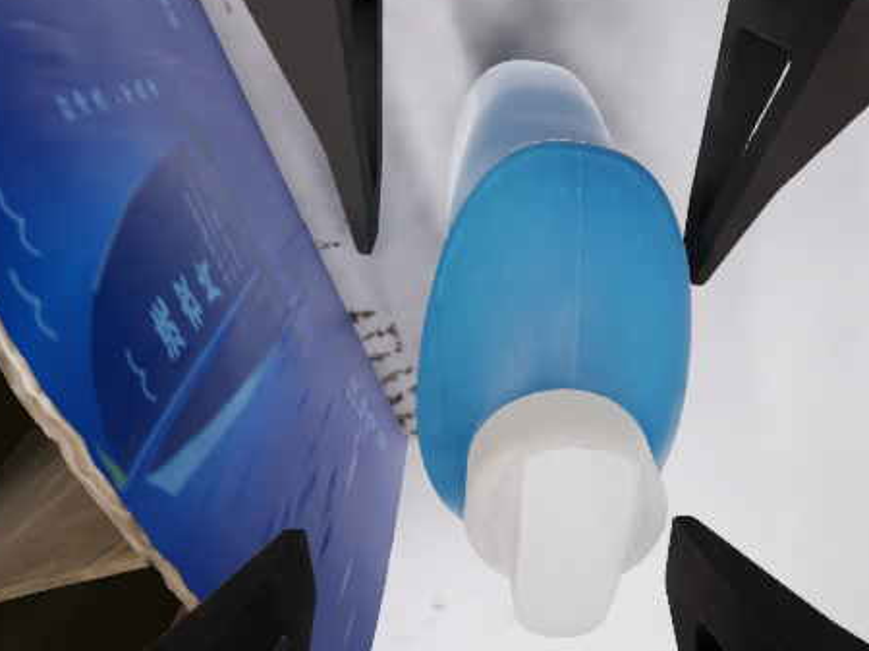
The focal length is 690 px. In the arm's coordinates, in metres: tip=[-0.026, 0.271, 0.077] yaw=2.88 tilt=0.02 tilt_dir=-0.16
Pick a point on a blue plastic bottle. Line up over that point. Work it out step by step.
Blue plastic bottle: pixel (609, 283)
Going straight down, the gripper lands at: (490, 537)
Gap right in the picture: about 0.020 m
Gap up in the picture: about 0.032 m
Picture right, in the arm's axes = (cos(yaw), sin(yaw)) = (cos(2.88), sin(2.88)) = (-0.966, 0.259)
Picture up, in the arm's axes = (-sin(yaw), cos(yaw)) = (-0.259, -0.966)
Move = gap right * picture right + gap up * picture up = 0.020 * (-0.966, 0.259) + 0.032 * (-0.259, -0.966) = (-0.028, -0.026) m
Target = tip + move = (-0.026, 0.271) + (-0.028, -0.026) = (-0.054, 0.245) m
Distance to move = sqrt((-0.028)^2 + (-0.026)^2) = 0.038 m
Lined up before the move (within 0.02 m)? 0.038 >= 0.02, so no
